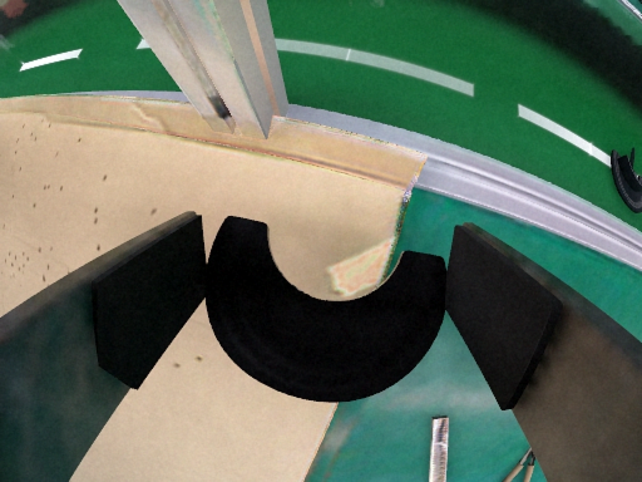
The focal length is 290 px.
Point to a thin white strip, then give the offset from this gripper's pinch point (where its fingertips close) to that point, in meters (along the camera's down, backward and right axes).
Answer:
(440, 449), offset (0.149, -0.074, 0.087)

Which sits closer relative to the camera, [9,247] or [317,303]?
[317,303]

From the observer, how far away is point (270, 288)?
9.3 cm

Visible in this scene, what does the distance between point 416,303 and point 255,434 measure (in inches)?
5.97

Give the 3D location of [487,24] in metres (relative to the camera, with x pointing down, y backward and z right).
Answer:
(-0.234, -0.223, 0.180)

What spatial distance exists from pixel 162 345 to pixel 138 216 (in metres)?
0.147

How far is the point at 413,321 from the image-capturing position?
0.303ft

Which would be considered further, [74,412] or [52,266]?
[52,266]

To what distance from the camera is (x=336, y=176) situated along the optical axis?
0.173 metres

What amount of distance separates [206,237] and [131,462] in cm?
21.3

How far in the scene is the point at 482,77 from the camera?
21.3 centimetres

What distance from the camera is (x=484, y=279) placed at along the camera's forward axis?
6.7cm

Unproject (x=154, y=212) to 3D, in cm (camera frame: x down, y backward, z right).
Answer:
(-1.9, -17.6, -11.2)

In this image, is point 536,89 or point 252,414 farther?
point 536,89

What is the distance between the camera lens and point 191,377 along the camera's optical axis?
0.170 metres

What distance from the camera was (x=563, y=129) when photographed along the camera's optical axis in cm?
20.7

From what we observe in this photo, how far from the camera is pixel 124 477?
0.162 meters

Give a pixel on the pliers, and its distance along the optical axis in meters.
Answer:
(523,458), 0.165 meters

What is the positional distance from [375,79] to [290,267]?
0.540 feet
